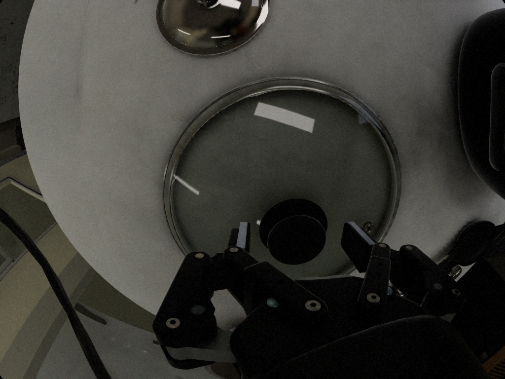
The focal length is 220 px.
Suppose you drive the end effector forward by 5 centimeters. Would you still come up short of the point at (368, 226)?
A) No
B) Yes
Answer: A) No
What's the range from the camera to the point at (305, 79)?
A) 9 centimeters
B) 15 centimeters
Answer: B) 15 centimeters
Which direction along each gripper axis, and how far, to get the fingertips on the point at (178, 236)?
A) 11 centimeters right / 2 centimeters up / 3 centimeters forward
B) 11 centimeters right / 2 centimeters down / 3 centimeters forward
C) 11 centimeters left / 2 centimeters up / 3 centimeters forward
D) 11 centimeters left / 2 centimeters down / 3 centimeters forward
Answer: D) 11 centimeters left / 2 centimeters down / 3 centimeters forward
With respect to the gripper, is the point at (368, 226) located on the left or on the right?
A) right
B) left
Answer: A) right
In the eye-in-hand camera, how far vertically is the point at (305, 79) from the gripper's approach line?
A) 12 centimeters down
B) 12 centimeters up
Answer: B) 12 centimeters up
